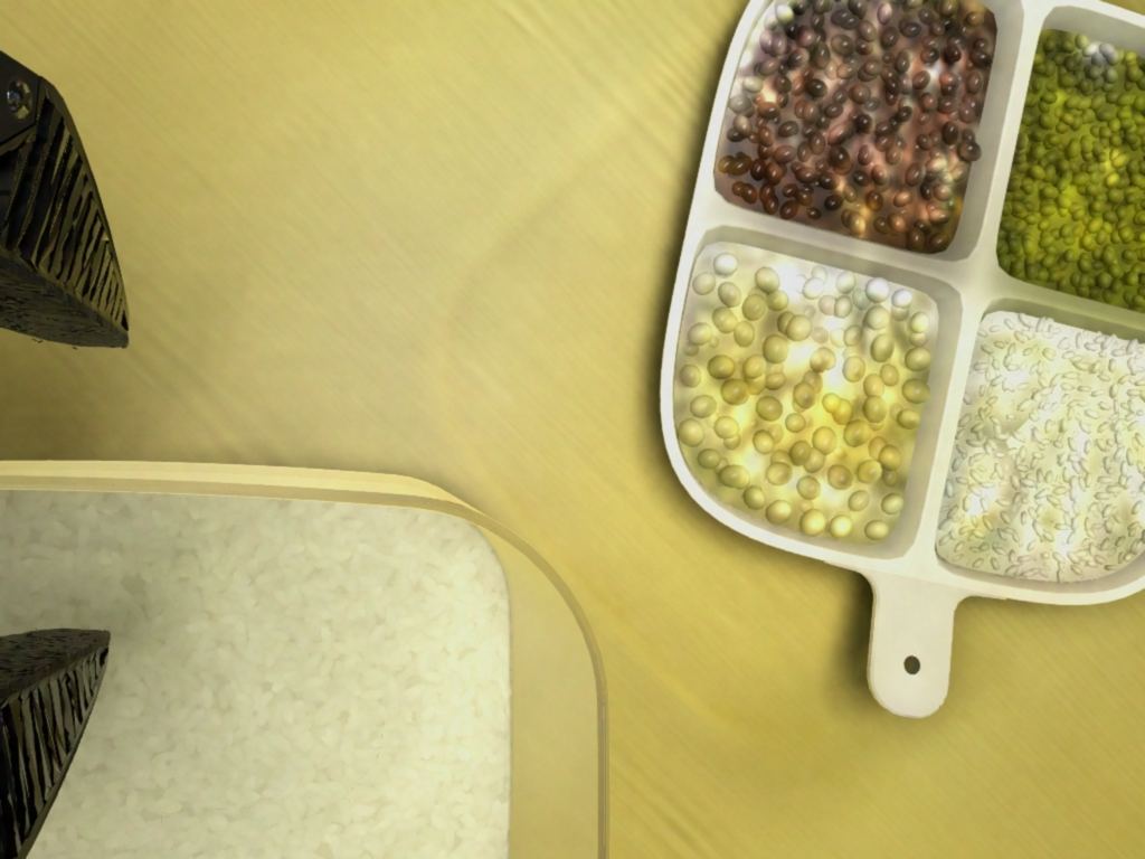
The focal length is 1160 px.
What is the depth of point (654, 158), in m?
0.313
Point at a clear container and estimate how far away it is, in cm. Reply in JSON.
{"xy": [571, 699], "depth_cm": 21.3}
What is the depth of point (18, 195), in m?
0.148
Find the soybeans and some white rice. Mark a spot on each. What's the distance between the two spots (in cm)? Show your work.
Soybeans: at (792, 484), depth ~ 31.0 cm
White rice: at (1068, 360), depth ~ 32.2 cm
Difference across the image ~ 8.5 cm
Depth difference = 32.2 - 31.0 = 1.2 cm
Total distance = sqrt(difference across the image**2 + depth difference**2) = sqrt(8.5**2 + 1.2**2) = 8.6 cm
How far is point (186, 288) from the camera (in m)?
0.292
